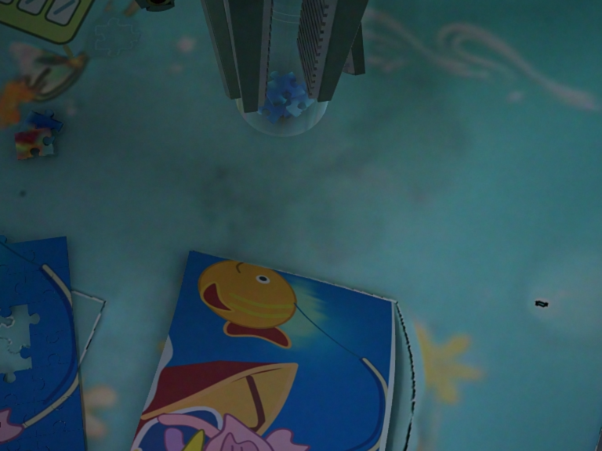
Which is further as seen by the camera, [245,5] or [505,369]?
[505,369]

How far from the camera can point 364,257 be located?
1.346 ft

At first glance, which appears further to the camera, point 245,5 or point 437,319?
point 437,319

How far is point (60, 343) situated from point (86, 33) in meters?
0.163

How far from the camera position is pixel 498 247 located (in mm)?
417

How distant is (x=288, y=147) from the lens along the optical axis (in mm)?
425

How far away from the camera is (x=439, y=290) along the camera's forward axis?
408 millimetres

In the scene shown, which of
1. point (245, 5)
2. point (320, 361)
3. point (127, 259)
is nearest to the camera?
point (245, 5)

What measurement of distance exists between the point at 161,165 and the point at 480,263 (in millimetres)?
165

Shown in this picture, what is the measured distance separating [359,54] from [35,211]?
0.172 m

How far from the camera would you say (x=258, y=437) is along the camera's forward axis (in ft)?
1.187

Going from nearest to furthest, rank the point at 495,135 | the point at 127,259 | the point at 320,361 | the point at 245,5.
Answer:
1. the point at 245,5
2. the point at 320,361
3. the point at 127,259
4. the point at 495,135

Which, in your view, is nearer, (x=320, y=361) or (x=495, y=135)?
(x=320, y=361)

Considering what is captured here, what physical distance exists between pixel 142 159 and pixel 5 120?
0.071 metres

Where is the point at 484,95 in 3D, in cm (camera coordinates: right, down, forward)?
(9.7, -6.9, 44.3)

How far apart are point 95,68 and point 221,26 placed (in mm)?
100

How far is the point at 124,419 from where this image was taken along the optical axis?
1.240 feet

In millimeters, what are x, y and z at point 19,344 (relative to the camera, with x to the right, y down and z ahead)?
(-129, 55, 385)

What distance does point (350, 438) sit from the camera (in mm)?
368

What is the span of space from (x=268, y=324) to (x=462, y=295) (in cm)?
9.8

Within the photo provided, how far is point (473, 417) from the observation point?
1.280 feet

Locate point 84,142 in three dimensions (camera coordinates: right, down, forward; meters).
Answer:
(-0.108, -0.041, 0.418)

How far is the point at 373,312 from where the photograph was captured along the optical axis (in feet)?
1.301
